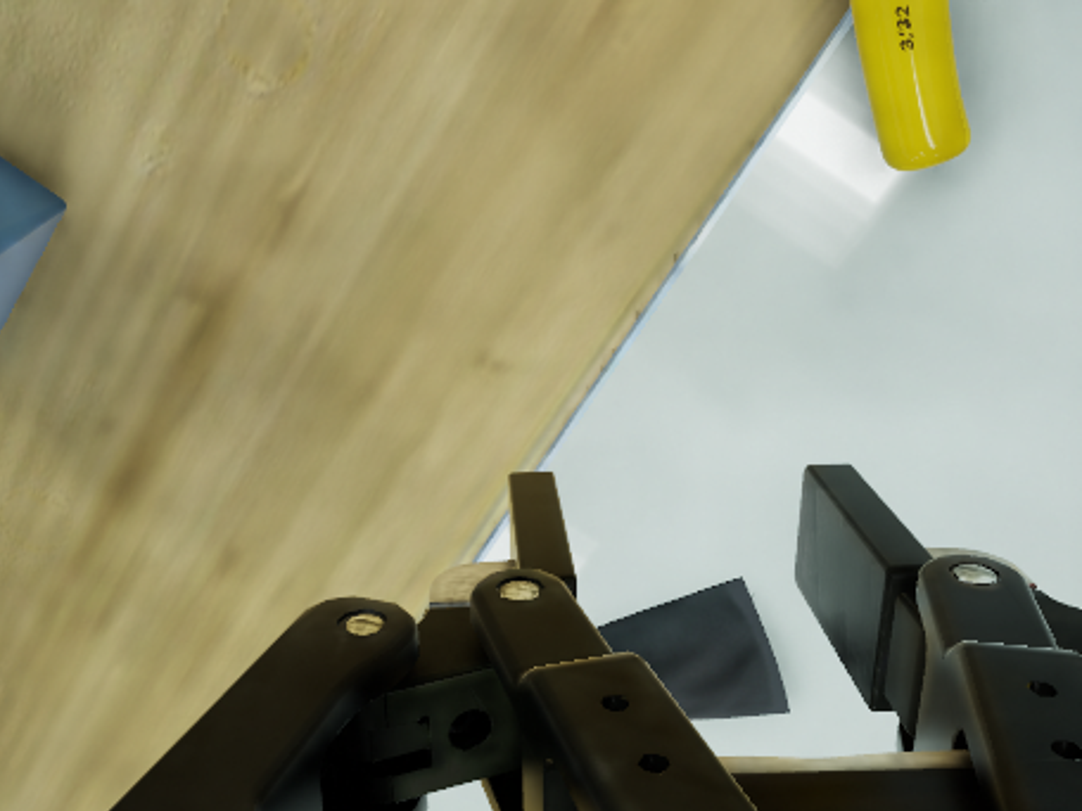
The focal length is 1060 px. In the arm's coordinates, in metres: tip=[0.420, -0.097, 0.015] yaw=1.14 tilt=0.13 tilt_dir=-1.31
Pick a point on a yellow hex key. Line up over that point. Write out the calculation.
Yellow hex key: at (902, 98)
Going straight down, the gripper lands at: (659, 399)
Offset right in the image ≈ 0.036 m
Offset up in the image ≈ 0.059 m
Image right, in the arm's axes = (cos(yaw), sin(yaw)) = (cos(1.14), sin(1.14)) = (0.418, 0.909)
Image up, in the arm's axes = (-sin(yaw), cos(yaw)) = (-0.909, 0.418)
Move = offset right × image right + offset up × image up = 0.036 × (0.418, 0.909) + 0.059 × (-0.909, 0.418) = (-0.039, 0.057) m
Goal = tip + move = (0.420, -0.097) + (-0.039, 0.057) = (0.381, -0.040) m
Length of the move = √((-0.039)² + 0.057²) = 0.069 m
Lined up to begin with (within 0.02 m)? 0.069 ≥ 0.02, so no
